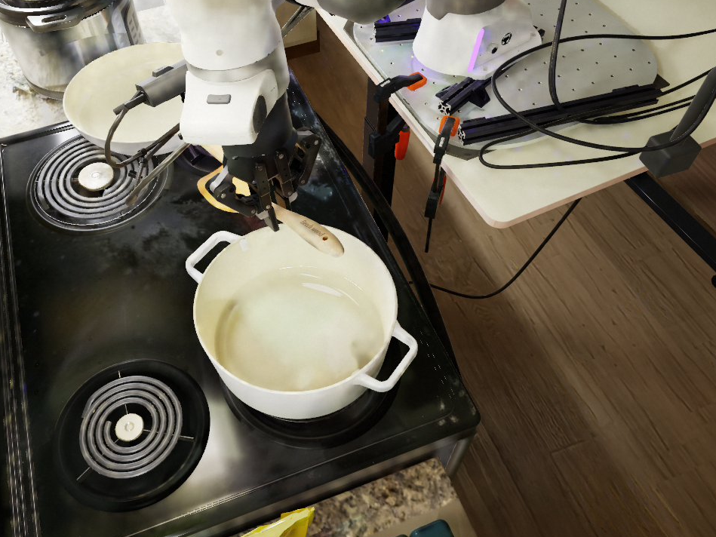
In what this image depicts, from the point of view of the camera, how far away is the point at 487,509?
1.625 m

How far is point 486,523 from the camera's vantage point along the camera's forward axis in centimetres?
160.6

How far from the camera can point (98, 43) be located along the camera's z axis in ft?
3.676

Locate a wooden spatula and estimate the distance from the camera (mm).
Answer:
(321, 233), 623 mm

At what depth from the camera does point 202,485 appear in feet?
2.438

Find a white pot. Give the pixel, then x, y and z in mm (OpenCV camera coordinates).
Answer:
(316, 350), at (-54, 105, 810)

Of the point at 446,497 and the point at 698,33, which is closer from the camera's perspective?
the point at 446,497

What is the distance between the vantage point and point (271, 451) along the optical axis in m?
0.769

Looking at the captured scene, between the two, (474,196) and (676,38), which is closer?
(474,196)

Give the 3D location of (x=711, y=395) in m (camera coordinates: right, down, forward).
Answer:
(0.968, 0.349, 1.822)

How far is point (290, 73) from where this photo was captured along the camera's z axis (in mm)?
1171

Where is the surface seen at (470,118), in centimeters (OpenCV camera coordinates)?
(18.3, -24.7, 104.8)

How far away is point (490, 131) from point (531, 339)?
3.415ft

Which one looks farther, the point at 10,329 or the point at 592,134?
the point at 592,134

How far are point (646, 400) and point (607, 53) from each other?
1.053 m

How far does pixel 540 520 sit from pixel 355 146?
138.4 cm

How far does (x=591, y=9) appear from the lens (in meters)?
1.224

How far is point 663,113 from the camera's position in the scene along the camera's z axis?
1083 millimetres

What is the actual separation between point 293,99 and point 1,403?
689 millimetres
